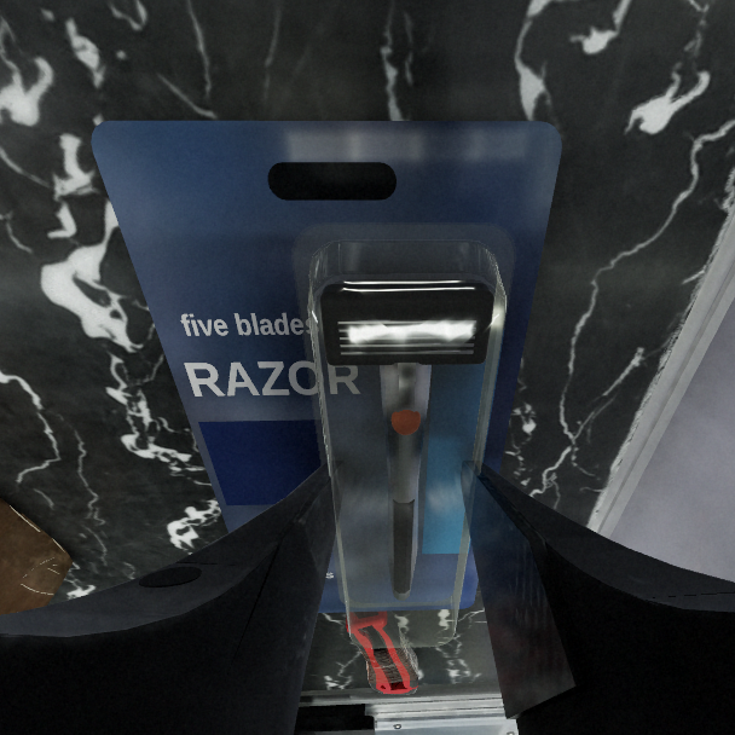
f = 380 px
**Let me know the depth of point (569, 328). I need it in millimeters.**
It's roughly 151 millimeters from the lens.

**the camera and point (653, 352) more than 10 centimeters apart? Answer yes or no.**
yes

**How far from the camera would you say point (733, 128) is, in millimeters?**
That's 109 millimeters.

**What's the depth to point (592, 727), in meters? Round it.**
0.05 meters or so.

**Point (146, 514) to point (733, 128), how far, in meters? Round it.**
Roughly 0.31 meters in a straight line.

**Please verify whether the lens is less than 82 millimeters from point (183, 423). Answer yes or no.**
no

